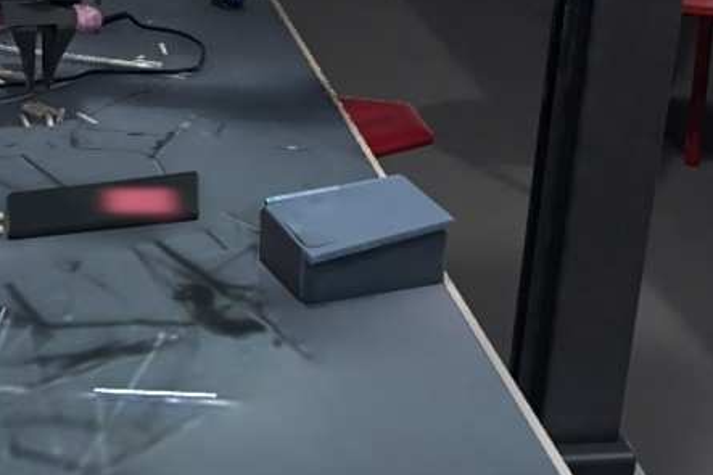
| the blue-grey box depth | 1.34m |
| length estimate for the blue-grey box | 0.16m |
